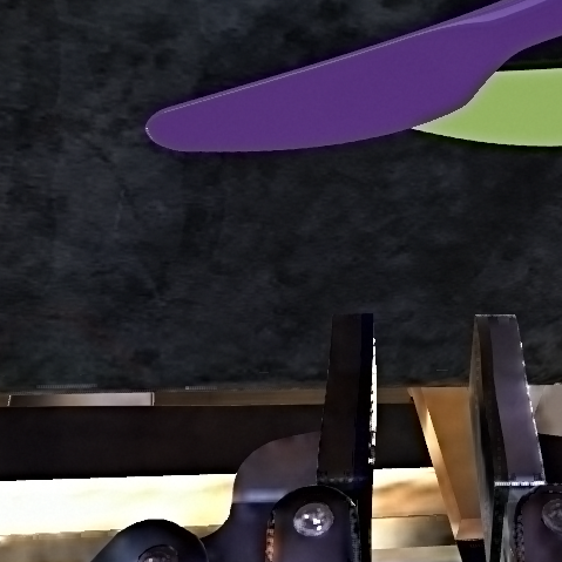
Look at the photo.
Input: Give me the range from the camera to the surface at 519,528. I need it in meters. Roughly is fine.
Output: 0.11 meters
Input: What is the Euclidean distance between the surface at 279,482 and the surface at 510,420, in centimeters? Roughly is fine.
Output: 3 centimeters
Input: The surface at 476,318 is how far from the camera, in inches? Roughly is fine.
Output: 6 inches
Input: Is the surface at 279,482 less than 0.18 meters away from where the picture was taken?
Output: yes
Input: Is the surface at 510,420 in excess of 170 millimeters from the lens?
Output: no
